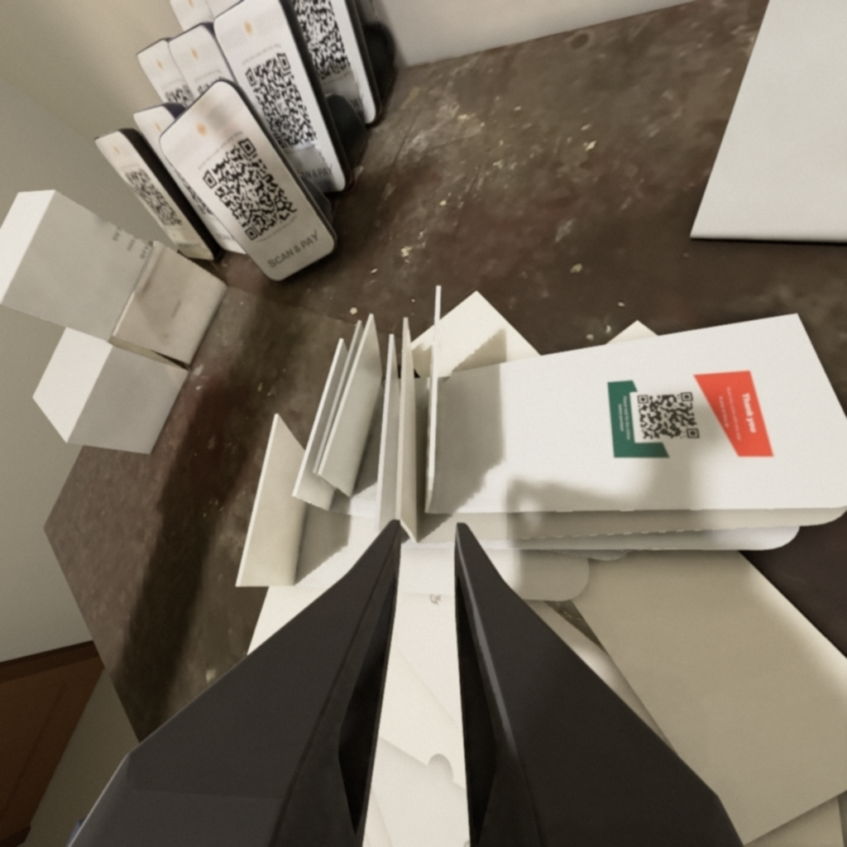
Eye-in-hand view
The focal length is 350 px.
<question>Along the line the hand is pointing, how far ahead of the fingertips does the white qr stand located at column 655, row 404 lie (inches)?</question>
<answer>3.9 in ahead.</answer>
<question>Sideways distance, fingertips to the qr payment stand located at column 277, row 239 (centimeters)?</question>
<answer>For the qr payment stand located at column 277, row 239: 17.3 cm left.</answer>
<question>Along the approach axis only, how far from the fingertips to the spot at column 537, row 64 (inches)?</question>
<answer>Looks like 13.8 in.</answer>
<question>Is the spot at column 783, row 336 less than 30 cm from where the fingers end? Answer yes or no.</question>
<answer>Yes.</answer>
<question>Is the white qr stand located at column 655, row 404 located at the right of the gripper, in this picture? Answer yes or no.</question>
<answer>Yes.</answer>
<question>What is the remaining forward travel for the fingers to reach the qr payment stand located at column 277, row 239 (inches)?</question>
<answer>I'd say 13.0 in.</answer>
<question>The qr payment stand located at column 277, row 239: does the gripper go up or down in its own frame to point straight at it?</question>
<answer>To aim directly at the qr payment stand located at column 277, row 239, the end effector must shift, in its own frame, up.</answer>
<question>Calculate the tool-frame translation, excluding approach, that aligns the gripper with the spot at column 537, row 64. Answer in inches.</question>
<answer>In the end effector's frame, pointing the fingers straight at the spot at column 537, row 64 calls for a shift of 3.4 in right and 9.2 in up.</answer>
